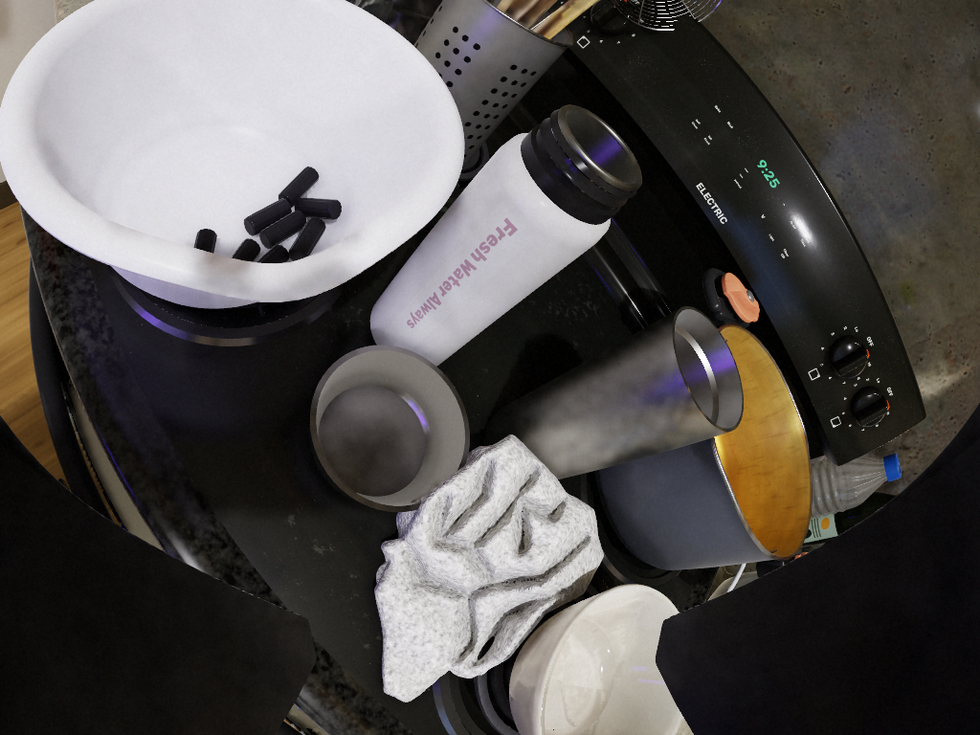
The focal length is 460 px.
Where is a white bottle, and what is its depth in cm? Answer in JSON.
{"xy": [510, 214], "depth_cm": 21.1}
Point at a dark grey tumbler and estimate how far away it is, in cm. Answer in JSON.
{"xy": [634, 383], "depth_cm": 24.2}
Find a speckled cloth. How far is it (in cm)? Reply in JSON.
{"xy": [493, 573], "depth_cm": 28.4}
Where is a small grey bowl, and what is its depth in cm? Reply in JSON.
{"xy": [400, 448], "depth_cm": 32.4}
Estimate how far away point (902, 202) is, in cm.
38.4
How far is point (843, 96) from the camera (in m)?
0.373
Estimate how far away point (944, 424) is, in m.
0.441
